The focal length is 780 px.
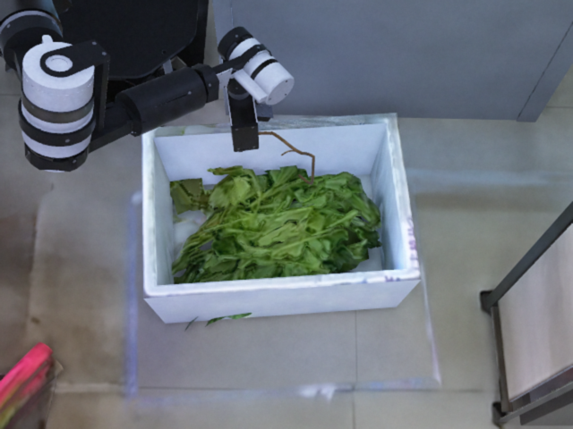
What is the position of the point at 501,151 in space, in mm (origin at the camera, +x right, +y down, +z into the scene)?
(587, -172, 2112)

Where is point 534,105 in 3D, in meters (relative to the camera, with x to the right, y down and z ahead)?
(0.662, -0.290, 2.066)

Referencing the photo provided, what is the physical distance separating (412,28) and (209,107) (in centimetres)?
64.5

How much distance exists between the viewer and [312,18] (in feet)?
5.717

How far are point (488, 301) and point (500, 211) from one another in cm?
26.1

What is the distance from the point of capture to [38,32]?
96.1 cm

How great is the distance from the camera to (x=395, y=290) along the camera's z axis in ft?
5.756

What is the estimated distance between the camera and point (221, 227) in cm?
184.7

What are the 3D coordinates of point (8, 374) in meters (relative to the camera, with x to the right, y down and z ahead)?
(-0.629, 0.364, 1.753)

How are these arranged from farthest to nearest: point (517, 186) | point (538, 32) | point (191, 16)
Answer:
1. point (517, 186)
2. point (191, 16)
3. point (538, 32)

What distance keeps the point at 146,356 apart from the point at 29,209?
50.9 centimetres

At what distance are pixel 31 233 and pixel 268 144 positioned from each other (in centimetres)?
66.5

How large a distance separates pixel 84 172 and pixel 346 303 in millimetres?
786

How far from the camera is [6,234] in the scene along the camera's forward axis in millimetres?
1999

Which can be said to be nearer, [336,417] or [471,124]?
[336,417]

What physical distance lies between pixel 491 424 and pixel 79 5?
4.654ft

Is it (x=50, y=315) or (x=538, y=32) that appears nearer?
(x=538, y=32)

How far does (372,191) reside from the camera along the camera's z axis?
6.665 feet

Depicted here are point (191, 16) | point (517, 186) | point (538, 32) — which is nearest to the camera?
point (538, 32)

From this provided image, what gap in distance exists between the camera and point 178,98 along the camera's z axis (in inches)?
40.97

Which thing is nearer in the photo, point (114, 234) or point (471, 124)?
point (114, 234)

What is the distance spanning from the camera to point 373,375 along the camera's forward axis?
1872mm

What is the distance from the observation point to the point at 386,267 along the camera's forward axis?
1899 mm
